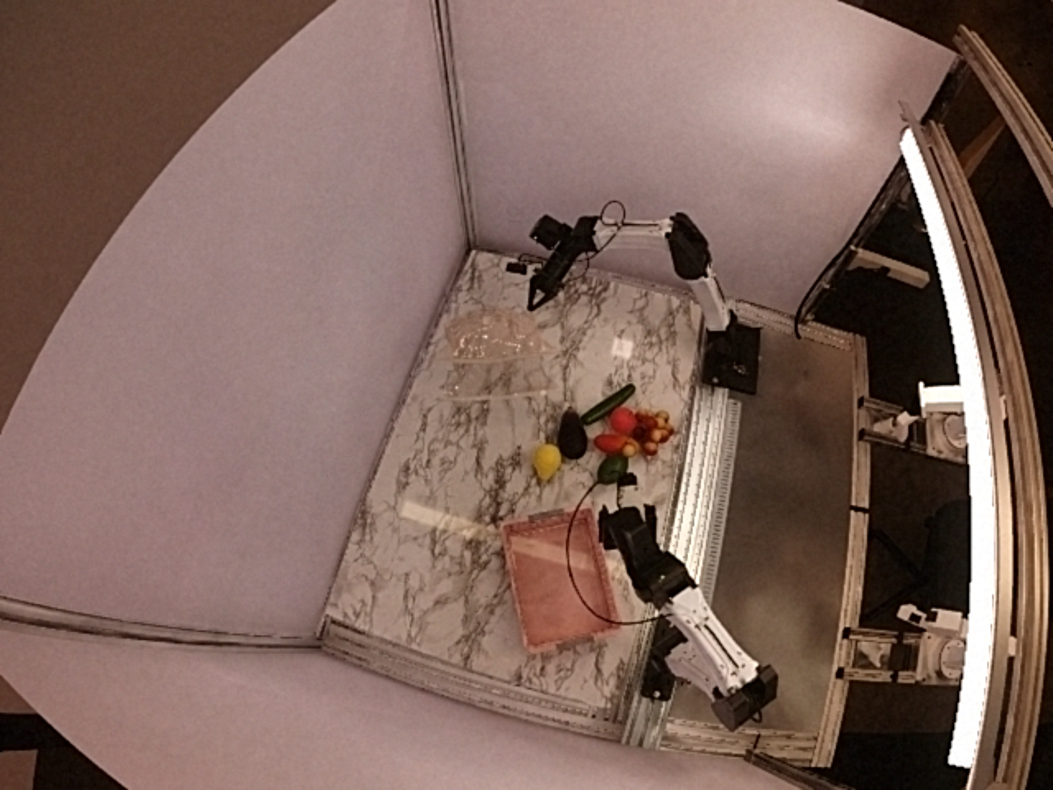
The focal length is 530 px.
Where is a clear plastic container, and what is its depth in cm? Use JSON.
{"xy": [486, 346], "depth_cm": 112.3}
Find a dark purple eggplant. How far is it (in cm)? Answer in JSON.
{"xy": [578, 440], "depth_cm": 123.4}
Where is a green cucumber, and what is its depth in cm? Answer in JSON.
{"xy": [599, 412], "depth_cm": 130.3}
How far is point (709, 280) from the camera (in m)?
1.140
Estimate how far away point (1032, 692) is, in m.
0.326
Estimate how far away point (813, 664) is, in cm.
104.8
